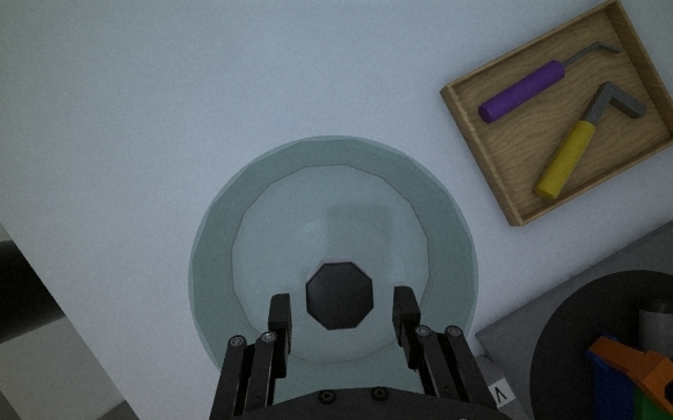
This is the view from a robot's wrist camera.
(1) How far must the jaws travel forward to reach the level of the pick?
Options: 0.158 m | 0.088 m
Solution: 0.158 m
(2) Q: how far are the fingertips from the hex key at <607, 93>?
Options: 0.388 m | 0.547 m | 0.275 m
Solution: 0.275 m
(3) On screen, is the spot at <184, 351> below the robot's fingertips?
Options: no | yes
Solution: yes
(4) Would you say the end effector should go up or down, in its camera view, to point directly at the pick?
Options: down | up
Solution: up
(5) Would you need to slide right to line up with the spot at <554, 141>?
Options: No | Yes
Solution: Yes
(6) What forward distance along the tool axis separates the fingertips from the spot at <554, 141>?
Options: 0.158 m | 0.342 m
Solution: 0.158 m
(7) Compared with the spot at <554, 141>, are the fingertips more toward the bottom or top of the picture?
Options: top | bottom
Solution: bottom
